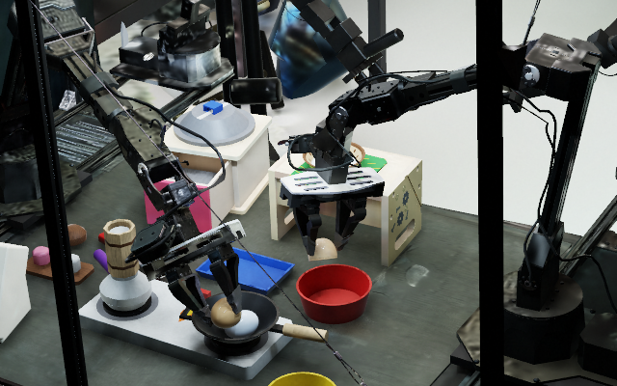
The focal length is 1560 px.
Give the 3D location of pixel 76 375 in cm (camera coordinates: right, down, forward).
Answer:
(-30.4, 23.9, 204.0)

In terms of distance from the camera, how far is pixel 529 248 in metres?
2.074

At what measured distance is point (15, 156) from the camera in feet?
8.327

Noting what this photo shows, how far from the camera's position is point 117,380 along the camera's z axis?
7.139ft

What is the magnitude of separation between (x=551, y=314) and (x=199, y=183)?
644 millimetres

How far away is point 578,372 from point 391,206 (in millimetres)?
417

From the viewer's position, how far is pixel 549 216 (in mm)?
2067

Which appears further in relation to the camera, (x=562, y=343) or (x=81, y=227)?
(x=81, y=227)

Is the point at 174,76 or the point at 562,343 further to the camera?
the point at 174,76

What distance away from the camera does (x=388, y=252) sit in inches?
94.25

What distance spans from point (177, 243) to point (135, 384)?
21.8 centimetres

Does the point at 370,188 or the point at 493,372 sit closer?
the point at 493,372

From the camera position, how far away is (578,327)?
2139mm

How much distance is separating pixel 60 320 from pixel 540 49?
27.72 inches

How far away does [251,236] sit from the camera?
8.207ft

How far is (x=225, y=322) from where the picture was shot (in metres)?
2.115

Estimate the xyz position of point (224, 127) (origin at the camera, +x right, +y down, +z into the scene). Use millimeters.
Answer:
(-138, -107, 2549)
